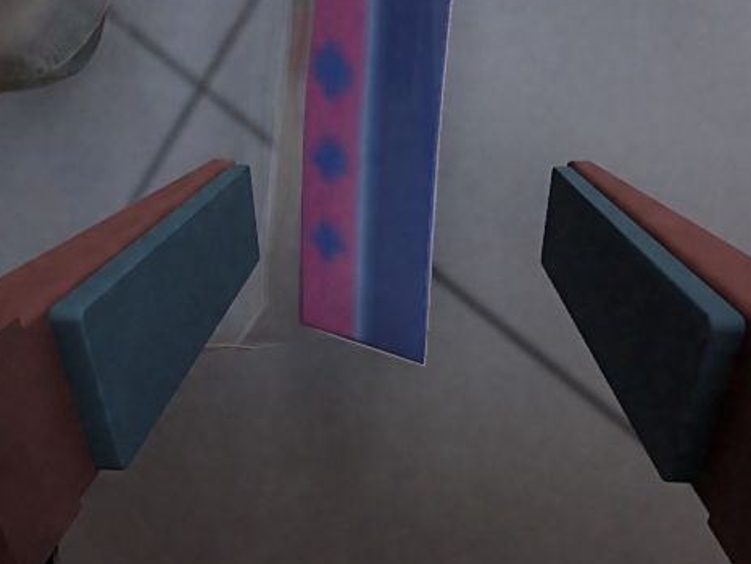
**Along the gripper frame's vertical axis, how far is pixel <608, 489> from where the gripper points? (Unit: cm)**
13.3 centimetres down

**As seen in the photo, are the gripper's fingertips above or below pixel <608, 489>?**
above

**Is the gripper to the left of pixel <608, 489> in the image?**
yes

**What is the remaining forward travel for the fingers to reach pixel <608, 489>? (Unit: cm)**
about 5.9 centimetres

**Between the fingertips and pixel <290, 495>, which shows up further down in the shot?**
pixel <290, 495>

